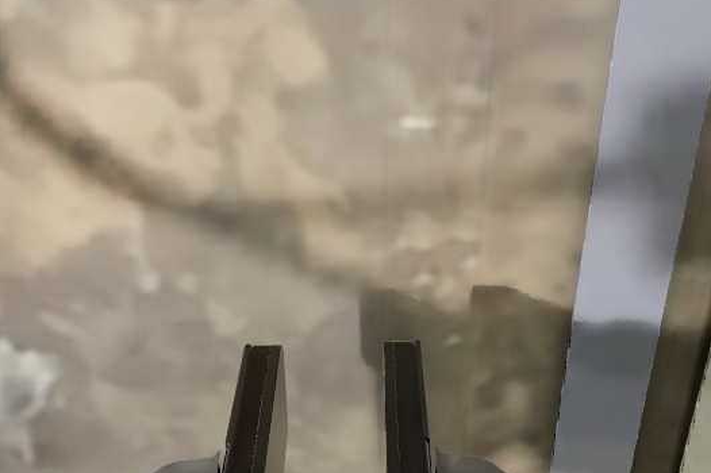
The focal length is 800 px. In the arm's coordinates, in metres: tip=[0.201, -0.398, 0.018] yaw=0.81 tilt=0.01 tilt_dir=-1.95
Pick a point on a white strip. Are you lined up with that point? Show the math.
White strip: at (652, 123)
Going straight down, the gripper lands at: (340, 292)
Gap right in the image ≈ 0.061 m
Gap up in the image ≈ 0.042 m
Image right, in the arm's axes = (cos(yaw), sin(yaw)) = (cos(0.81), sin(0.81)) = (0.689, 0.724)
Image up, in the arm's axes = (-sin(yaw), cos(yaw)) = (-0.724, 0.689)
Move = gap right · image right + gap up · image up = 0.061 · (0.689, 0.724) + 0.042 · (-0.724, 0.689) = (0.012, 0.073) m
Target = tip + move = (0.201, -0.398) + (0.012, 0.073) = (0.213, -0.325) m
Distance to move = √(0.012² + 0.073²) = 0.074 m
Lined up (within 0.02 m)? 0.074 ≥ 0.02, so no
